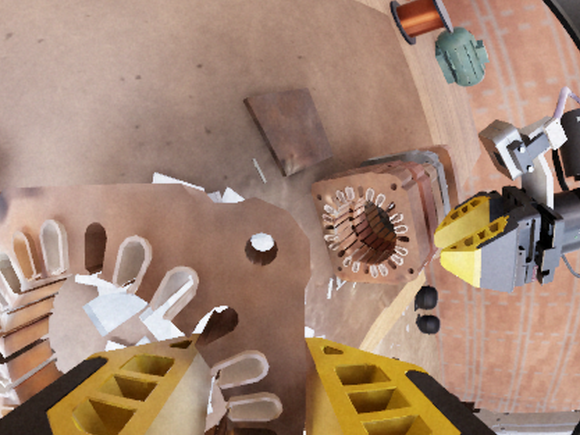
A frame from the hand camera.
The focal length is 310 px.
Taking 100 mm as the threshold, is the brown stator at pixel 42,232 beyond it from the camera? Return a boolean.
False
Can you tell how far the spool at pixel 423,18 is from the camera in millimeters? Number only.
582
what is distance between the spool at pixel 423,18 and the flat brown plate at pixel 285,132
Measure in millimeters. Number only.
577
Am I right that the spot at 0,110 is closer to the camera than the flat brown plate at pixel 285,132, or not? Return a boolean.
True
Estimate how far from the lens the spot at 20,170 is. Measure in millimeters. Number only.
140
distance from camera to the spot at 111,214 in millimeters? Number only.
62
